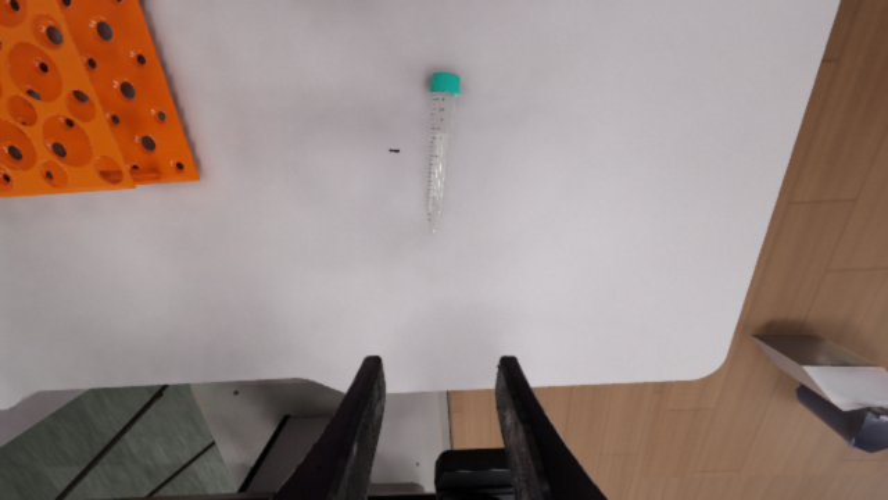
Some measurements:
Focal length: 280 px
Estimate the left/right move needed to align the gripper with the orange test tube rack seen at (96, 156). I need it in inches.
Left: 8.4 inches
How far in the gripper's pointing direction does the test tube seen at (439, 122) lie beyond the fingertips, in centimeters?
14.5 centimeters
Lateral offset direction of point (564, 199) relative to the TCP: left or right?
Right
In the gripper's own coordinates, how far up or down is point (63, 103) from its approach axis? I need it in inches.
Up: 3.5 inches
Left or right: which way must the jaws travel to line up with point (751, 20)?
Right
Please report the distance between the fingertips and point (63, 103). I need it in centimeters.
26.3 centimeters
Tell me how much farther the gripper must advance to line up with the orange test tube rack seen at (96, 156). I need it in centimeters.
10.6 centimeters
